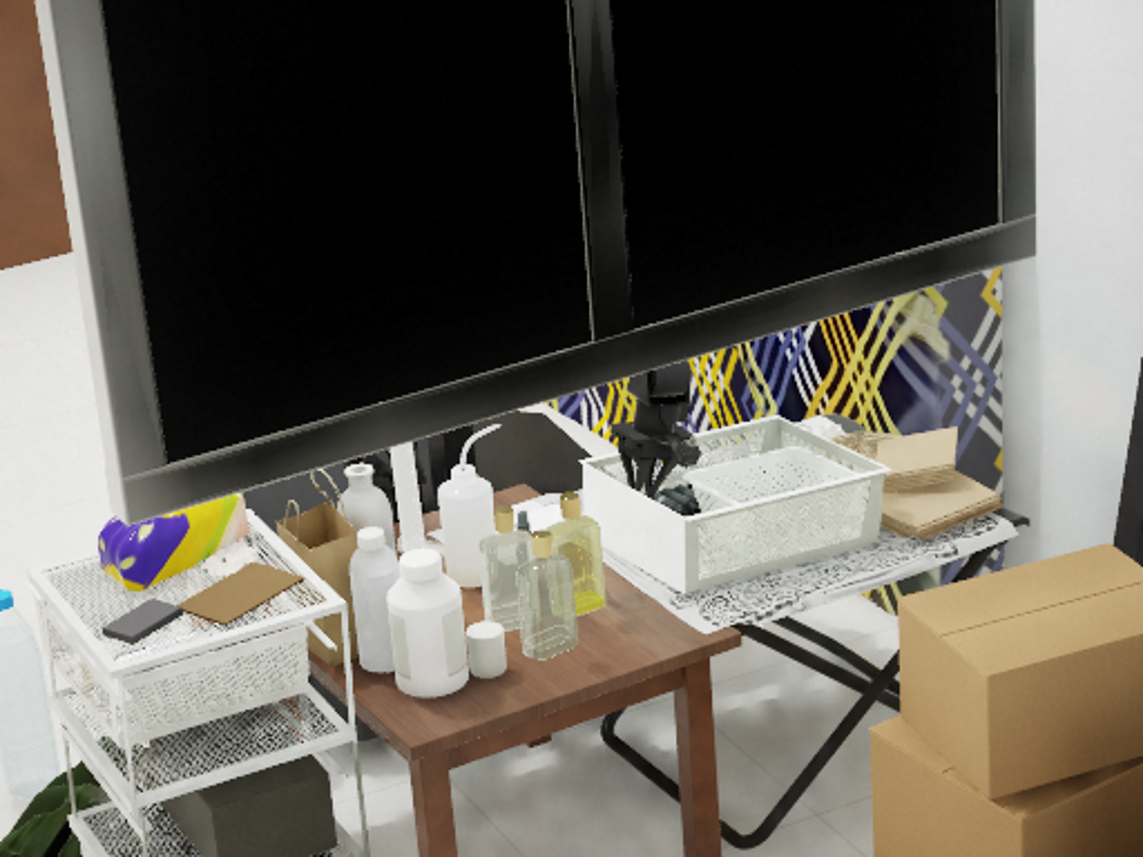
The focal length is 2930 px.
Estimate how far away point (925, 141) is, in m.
3.152
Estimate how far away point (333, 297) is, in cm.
284.5
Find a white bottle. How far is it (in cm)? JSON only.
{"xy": [425, 605], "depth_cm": 373.6}
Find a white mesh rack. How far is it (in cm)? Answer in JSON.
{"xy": [77, 621], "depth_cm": 369.8}
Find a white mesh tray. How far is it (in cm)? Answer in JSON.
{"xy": [626, 514], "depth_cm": 406.8}
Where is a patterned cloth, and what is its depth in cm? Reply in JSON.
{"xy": [876, 561], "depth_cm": 407.1}
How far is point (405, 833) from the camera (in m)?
4.248
